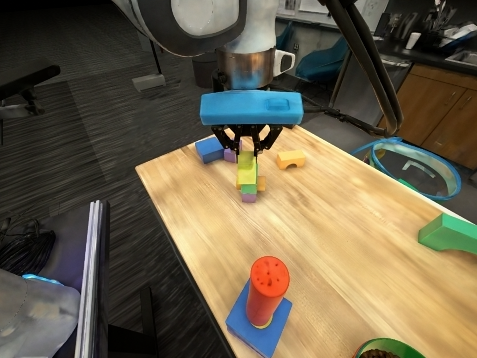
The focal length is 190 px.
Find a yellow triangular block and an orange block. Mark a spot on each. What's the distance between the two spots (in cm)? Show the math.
Yellow triangular block: at (249, 173), depth ≈ 42.0 cm
Orange block: at (288, 158), depth ≈ 58.1 cm
Difference in the image plane ≈ 13.3 cm
Depth difference = 58.1 − 42.0 = 16.1 cm
Straight-line distance = √(difference in the image plane² + depth difference²) = √(13.3² + 16.1²) = 20.9 cm
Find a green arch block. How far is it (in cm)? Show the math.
Pixel: (453, 234)
Edge pixels: (447, 249), (449, 215)
Span in pixels = √((449 − 447)² + (249 − 215)²) = 34 px
Actual span ≈ 7.3 cm
Depth = focal length × actual span / span in pixels = 190 × 7.3 / 34 = 40.8 cm
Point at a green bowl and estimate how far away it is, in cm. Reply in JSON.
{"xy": [388, 347], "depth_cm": 28.4}
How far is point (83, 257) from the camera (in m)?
0.538
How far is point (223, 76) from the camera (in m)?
0.282
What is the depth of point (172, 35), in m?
0.193
